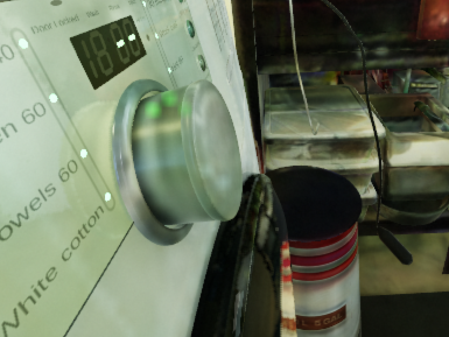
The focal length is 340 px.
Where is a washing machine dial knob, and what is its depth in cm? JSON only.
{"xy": [204, 167], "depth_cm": 10.2}
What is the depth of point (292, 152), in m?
0.948
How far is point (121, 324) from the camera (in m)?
0.088
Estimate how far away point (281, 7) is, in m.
0.783
